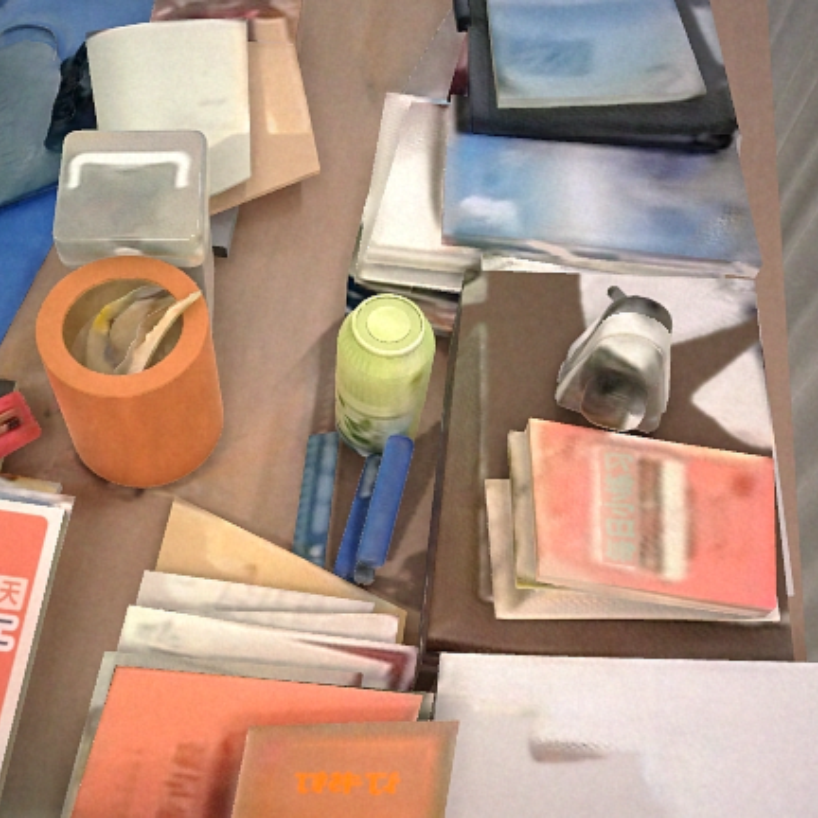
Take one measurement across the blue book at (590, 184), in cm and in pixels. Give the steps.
Physical span ≈ 27.5 cm
Edges: (445, 169), (747, 201)
Span in the image = √((747 - 445)² + (201 - 169)²) = 304 px
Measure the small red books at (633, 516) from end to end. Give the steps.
Physical span ≈ 17.1 cm
Edges: (530, 501), (774, 537)
Span in the image = √((774 - 530)² + (537 - 501)²) = 247 px
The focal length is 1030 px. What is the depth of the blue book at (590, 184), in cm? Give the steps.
Distance = focal length · physical span / span in the image = 1030 · 27.5 / 304 = 93.2 cm
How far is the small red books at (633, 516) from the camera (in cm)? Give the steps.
Distance = focal length · physical span / span in the image = 1030 · 17.1 / 247 = 71.3 cm
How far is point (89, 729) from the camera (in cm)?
71.0
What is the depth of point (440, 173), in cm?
97.4
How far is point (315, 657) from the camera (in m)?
0.751
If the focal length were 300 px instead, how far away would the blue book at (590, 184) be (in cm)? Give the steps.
Distance = focal length · physical span / span in the image = 300 · 27.5 / 304 = 27.1 cm
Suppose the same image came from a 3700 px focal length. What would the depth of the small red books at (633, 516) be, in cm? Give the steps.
Distance = focal length · physical span / span in the image = 3700 · 17.1 / 247 = 256.2 cm
